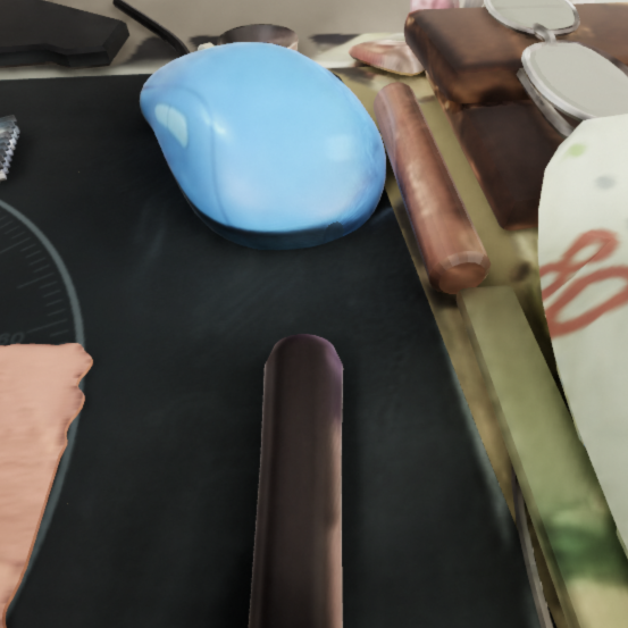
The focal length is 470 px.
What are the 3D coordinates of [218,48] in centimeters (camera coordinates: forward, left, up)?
(17.7, 3.6, 10.0)

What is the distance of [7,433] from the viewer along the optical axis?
4.57 inches

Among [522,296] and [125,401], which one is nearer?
[125,401]

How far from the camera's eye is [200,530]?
4.05 inches

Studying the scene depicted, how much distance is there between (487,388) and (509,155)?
9.0 centimetres

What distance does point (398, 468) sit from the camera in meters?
0.111

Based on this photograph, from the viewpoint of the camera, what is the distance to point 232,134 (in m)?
0.149

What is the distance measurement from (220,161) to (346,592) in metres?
0.123

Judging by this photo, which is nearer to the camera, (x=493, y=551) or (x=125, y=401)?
(x=493, y=551)

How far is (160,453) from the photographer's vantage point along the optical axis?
0.375 ft

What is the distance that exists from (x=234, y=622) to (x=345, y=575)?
2.4cm

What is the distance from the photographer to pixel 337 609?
0.082m

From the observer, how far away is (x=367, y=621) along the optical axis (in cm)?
9.2

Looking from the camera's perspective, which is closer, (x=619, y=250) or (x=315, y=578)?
(x=315, y=578)

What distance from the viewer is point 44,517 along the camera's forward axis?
0.105 m

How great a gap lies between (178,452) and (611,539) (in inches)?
3.80

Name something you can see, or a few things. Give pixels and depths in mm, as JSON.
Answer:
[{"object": "blue mouse", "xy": [283, 162], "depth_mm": 148}, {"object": "reddish-brown cylinder", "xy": [392, 119], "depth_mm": 179}, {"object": "dark maroon cylinder", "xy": [306, 416], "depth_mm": 100}, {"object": "glasses", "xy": [549, 68], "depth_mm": 160}]

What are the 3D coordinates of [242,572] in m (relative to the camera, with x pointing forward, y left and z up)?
(0.098, 0.015, -0.054)
